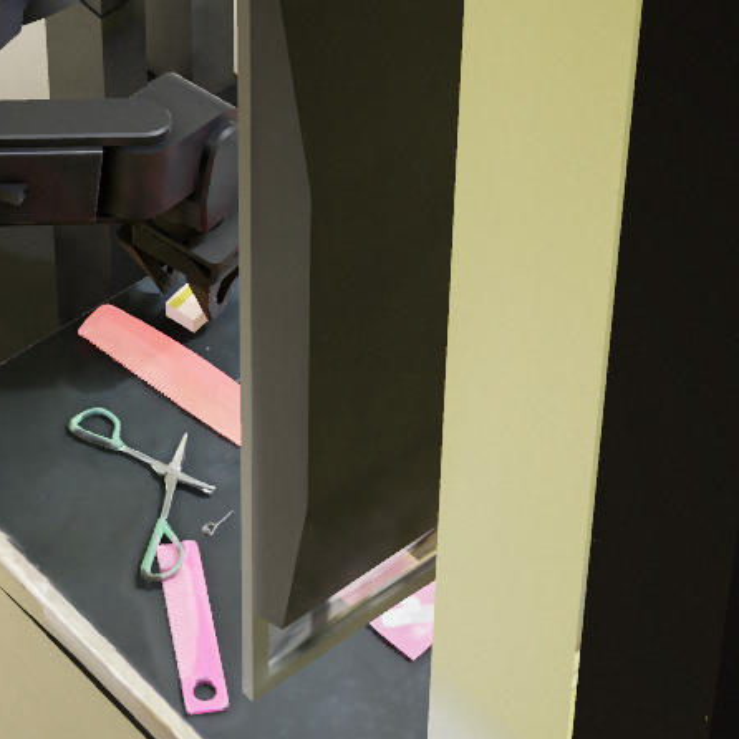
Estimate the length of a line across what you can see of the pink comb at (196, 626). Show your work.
Actual size: about 2.9 cm
Edge pixels: (172, 631), (213, 623)
Size in the image = sqrt((213 - 172)^2 + (631 - 623)^2) = 42 px
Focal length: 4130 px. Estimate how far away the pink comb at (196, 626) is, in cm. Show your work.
Depth = focal length * actual size / size in the image = 4130 * 2.9 / 42 = 285.2 cm
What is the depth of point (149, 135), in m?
2.80
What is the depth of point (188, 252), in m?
2.91
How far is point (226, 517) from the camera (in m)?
2.90
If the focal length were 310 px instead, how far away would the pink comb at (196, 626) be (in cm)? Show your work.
Depth = focal length * actual size / size in the image = 310 * 2.9 / 42 = 21.4 cm
